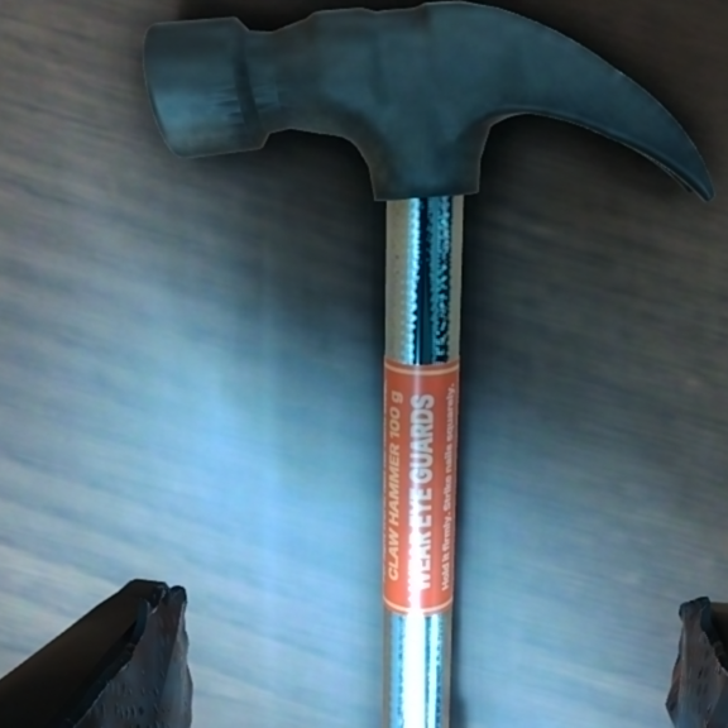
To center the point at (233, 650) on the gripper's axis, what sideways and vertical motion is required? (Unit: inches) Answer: 1.3 inches left, then 1.7 inches down
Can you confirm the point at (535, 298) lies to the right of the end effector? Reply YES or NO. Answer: YES
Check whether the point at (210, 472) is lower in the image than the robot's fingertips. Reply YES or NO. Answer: NO
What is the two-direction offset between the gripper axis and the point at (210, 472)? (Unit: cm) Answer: 3.4 centimetres left, then 1.5 centimetres down
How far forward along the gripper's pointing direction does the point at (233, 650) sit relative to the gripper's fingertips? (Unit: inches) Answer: Approx. 1.7 inches
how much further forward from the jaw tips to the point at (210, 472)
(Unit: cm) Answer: Approx. 4.9 centimetres
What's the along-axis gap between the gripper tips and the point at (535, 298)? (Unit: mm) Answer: Approx. 56 millimetres
